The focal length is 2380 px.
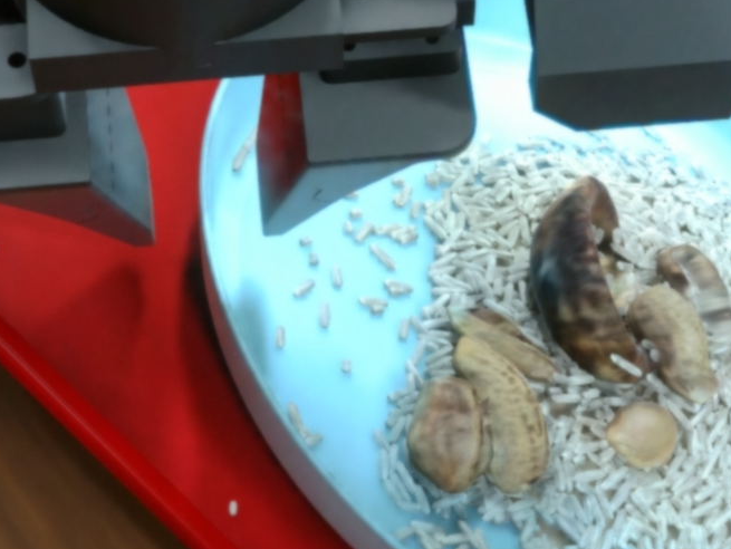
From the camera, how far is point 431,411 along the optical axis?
1.533ft

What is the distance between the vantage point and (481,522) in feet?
1.533

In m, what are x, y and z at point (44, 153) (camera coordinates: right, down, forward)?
(-0.053, -0.020, 0.394)

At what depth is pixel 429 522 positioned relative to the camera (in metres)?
0.461

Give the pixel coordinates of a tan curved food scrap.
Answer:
(655, 318)

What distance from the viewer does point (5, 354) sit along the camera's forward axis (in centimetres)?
42.8

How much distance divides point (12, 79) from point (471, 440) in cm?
13.1

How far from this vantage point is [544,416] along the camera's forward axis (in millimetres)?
481

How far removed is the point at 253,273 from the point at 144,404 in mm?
42

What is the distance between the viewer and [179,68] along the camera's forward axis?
1.203 ft

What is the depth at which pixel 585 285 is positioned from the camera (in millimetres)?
482

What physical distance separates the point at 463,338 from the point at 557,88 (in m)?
0.110

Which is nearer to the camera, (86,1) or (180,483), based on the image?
(86,1)

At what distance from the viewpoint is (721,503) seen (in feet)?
1.597

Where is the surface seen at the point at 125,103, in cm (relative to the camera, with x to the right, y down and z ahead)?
(-4.4, -3.2, 44.0)

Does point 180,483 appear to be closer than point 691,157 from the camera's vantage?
Yes

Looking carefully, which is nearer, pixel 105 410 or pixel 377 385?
pixel 105 410

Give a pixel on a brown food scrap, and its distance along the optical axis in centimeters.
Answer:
(573,247), 48.5 centimeters

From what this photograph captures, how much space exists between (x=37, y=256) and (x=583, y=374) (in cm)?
11.3
